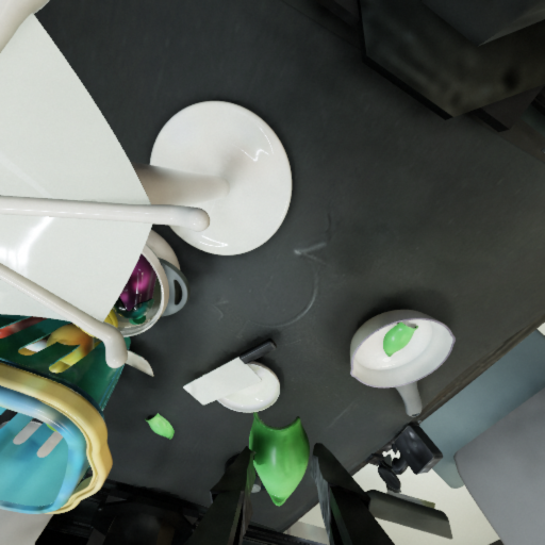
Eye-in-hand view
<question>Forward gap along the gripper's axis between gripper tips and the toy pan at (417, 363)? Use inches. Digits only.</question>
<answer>6.4</answer>
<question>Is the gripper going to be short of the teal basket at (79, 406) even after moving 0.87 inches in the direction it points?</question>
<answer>Yep</answer>
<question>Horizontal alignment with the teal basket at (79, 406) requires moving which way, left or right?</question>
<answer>left</answer>
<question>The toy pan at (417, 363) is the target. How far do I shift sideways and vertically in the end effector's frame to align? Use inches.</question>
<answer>right: 7.4 and down: 0.9</answer>
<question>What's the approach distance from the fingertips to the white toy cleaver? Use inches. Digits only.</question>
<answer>6.8</answer>
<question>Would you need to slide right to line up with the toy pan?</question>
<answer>Yep</answer>
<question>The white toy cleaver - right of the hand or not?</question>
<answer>Nope</answer>
